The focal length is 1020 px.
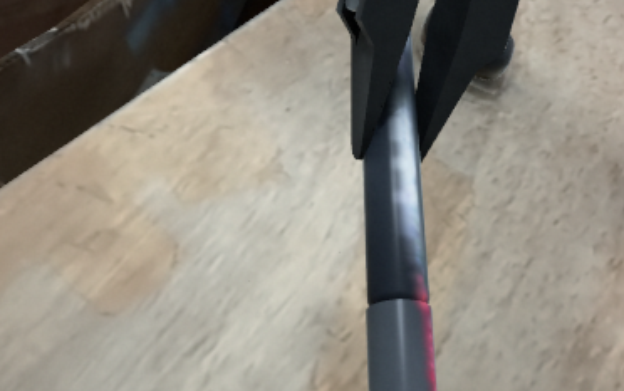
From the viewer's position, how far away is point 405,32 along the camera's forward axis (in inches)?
9.36

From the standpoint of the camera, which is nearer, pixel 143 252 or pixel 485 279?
pixel 143 252

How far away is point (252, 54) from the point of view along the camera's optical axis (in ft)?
1.657

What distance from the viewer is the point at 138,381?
380mm

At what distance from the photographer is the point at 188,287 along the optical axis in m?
0.412

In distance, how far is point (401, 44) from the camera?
0.239 meters

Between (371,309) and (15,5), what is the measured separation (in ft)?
4.509

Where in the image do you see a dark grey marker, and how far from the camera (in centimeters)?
(396, 212), 23.9 centimeters

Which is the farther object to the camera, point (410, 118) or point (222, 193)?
point (222, 193)

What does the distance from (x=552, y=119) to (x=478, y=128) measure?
5.3 cm

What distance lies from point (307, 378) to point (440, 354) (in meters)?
0.064

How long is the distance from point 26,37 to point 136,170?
120.9 cm

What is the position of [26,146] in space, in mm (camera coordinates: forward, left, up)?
(924, 259, 44)

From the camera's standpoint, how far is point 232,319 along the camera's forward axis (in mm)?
410

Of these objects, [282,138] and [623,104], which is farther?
[623,104]

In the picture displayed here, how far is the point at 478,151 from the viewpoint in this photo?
52.2cm

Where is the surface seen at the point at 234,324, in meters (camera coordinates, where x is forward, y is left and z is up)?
(0.409, 0.031, -0.052)

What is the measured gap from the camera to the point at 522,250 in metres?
0.491
